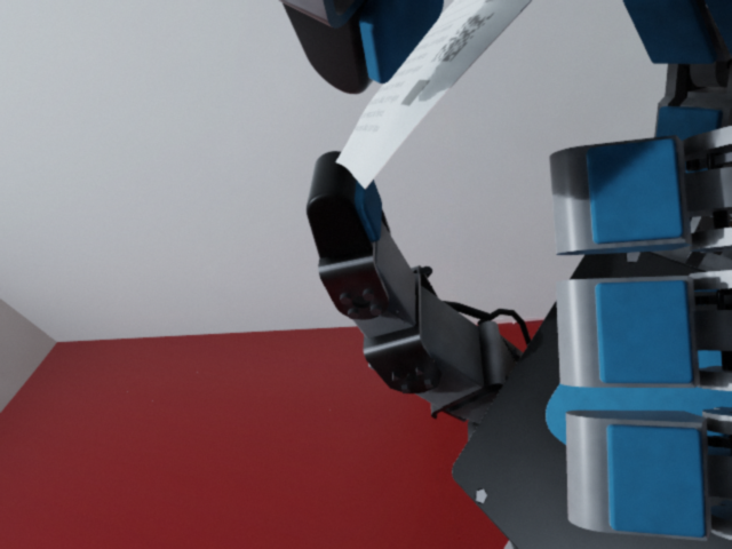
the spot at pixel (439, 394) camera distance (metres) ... 0.236
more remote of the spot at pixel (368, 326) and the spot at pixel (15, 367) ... spot at pixel (15, 367)
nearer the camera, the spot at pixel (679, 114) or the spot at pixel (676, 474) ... spot at pixel (676, 474)
